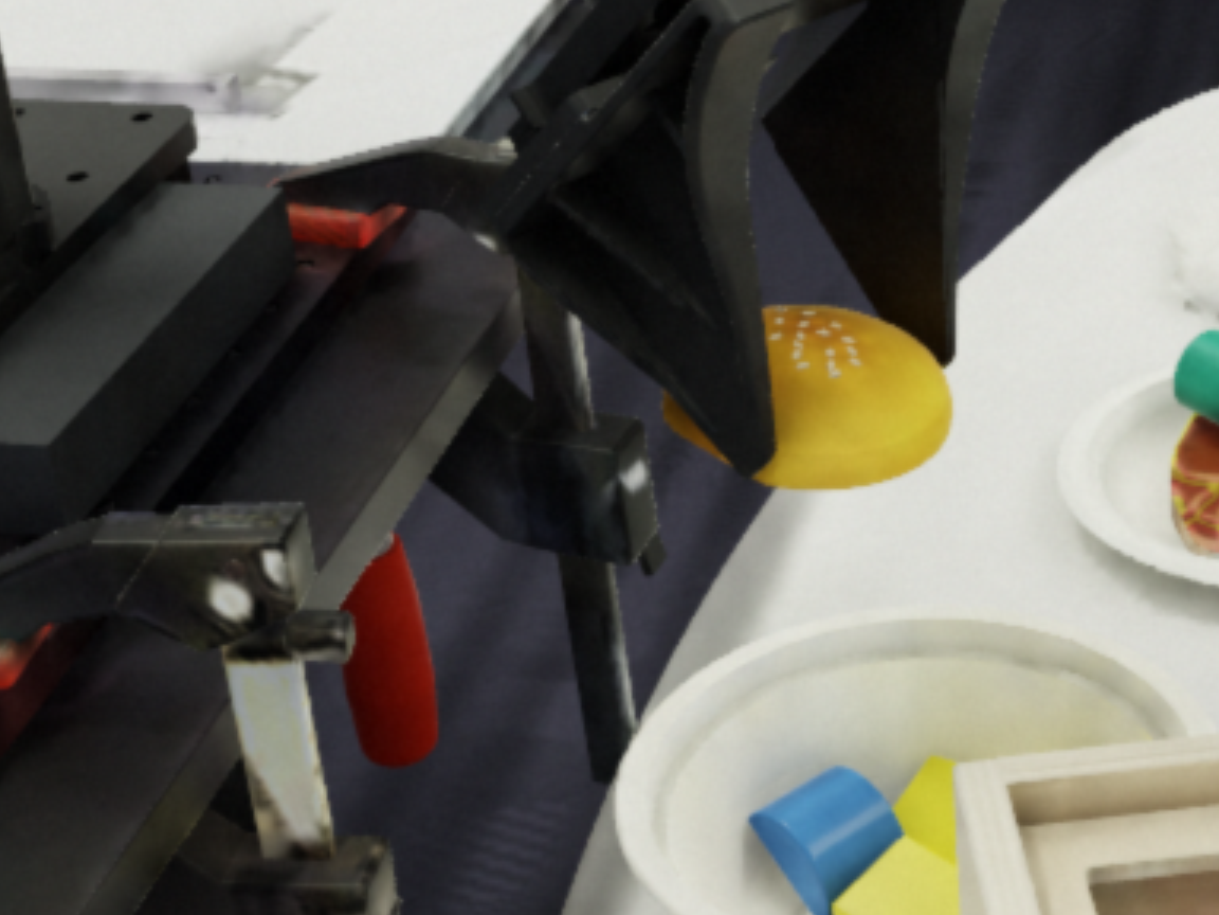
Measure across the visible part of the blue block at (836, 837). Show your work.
Physical span ≈ 3.4 cm
Edges: (784, 874), (888, 803)
Span in pixels = √((888 - 784)² + (874 - 803)²) = 126 px
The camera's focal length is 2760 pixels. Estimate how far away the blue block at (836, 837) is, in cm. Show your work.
Distance = focal length × physical span / span in pixels = 2760 × 3.4 / 126 = 74.5 cm
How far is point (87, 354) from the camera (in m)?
0.679
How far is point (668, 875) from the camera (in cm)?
67.4
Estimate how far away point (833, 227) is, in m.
0.680
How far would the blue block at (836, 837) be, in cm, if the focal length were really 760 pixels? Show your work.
Distance = focal length × physical span / span in pixels = 760 × 3.4 / 126 = 20.5 cm
